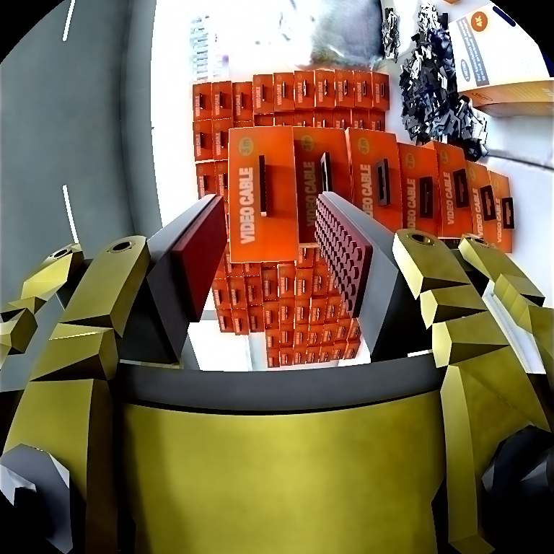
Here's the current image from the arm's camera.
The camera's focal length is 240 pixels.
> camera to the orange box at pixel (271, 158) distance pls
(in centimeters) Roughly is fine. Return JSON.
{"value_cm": 15}
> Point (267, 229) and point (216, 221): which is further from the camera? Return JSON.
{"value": "point (267, 229)"}
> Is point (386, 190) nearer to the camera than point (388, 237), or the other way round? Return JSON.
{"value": "point (388, 237)"}
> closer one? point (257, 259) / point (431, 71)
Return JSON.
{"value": "point (257, 259)"}
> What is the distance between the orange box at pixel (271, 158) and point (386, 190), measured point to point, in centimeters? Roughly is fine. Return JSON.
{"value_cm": 9}
